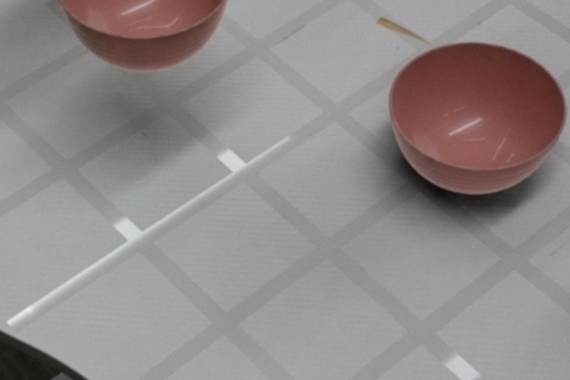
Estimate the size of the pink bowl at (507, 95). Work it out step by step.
Physical size ≈ 11.5 cm
Edge pixels: (390, 118), (565, 118)
Size in pixels = 565 - 390 = 175 px
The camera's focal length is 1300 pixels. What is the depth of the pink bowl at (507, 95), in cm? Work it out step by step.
Depth = focal length × physical size / size in pixels = 1300 × 11.5 / 175 = 85.4 cm
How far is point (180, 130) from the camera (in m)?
0.962
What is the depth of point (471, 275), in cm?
86.0
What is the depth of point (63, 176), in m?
0.945
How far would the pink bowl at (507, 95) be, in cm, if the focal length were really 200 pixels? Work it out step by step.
Depth = focal length × physical size / size in pixels = 200 × 11.5 / 175 = 13.1 cm
